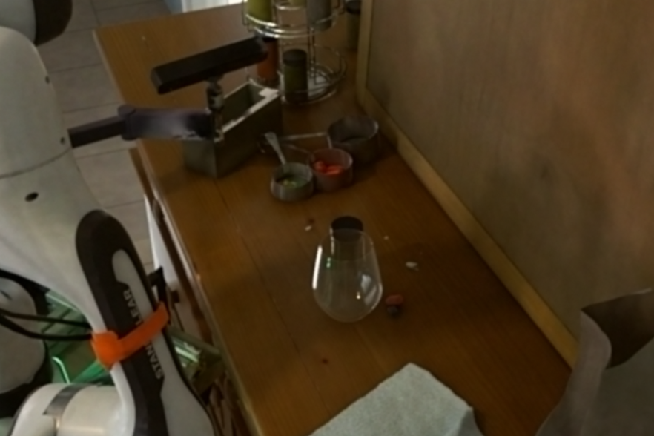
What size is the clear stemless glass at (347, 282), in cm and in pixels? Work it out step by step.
Real size ≈ 11.9 cm
Opposite edges: (347, 229), (347, 321)
Size in pixels = 321 - 229 = 92 px
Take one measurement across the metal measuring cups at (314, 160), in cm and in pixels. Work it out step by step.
Real size ≈ 17.6 cm
Opposite edges: (275, 168), (380, 147)
Size in pixels = √((380 - 275)² + (168 - 147)²) = 107 px
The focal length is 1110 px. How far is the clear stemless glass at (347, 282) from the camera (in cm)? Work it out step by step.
Depth = focal length × real size / size in pixels = 1110 × 11.9 / 92 = 143.6 cm
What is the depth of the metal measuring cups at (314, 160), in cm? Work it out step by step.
Depth = focal length × real size / size in pixels = 1110 × 17.6 / 107 = 182.6 cm
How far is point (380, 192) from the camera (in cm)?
169.8
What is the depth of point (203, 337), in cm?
183.6
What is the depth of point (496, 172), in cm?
148.6
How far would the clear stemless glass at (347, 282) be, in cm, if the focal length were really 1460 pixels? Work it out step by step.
Depth = focal length × real size / size in pixels = 1460 × 11.9 / 92 = 188.8 cm
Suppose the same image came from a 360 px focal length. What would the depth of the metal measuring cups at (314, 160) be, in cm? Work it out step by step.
Depth = focal length × real size / size in pixels = 360 × 17.6 / 107 = 59.2 cm
